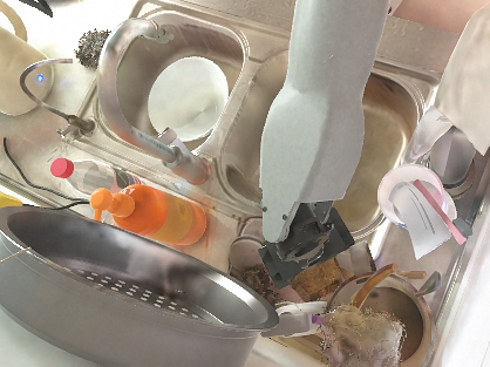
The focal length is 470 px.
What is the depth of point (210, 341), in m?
0.370
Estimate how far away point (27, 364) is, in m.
0.327
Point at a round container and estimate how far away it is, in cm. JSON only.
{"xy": [397, 311], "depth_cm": 74.3}
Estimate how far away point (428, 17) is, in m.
1.722
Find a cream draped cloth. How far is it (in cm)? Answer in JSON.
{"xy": [465, 86], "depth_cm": 47.6}
